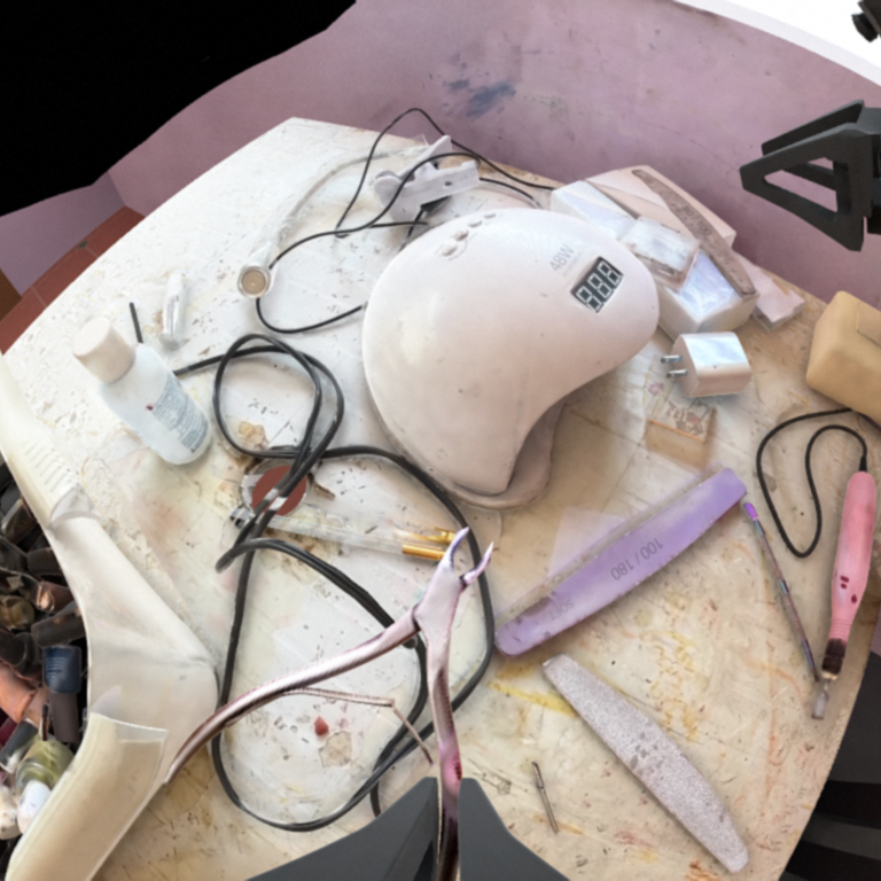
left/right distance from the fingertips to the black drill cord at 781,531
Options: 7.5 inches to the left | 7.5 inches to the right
7.5 inches to the right
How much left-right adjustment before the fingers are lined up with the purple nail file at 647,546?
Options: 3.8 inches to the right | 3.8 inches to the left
3.8 inches to the right
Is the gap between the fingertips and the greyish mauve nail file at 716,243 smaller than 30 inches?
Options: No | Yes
Yes
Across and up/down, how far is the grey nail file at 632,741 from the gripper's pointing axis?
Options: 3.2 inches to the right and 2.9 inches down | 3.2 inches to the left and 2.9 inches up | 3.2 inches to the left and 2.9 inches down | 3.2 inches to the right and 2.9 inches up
3.2 inches to the right and 2.9 inches down
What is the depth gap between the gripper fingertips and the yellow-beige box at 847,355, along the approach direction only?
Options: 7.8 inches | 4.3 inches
7.8 inches
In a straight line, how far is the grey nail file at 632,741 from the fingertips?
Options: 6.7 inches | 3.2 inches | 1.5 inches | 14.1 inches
6.7 inches
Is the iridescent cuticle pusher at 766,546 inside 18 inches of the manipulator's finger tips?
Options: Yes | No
Yes
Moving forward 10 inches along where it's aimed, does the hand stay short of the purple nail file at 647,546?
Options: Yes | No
No
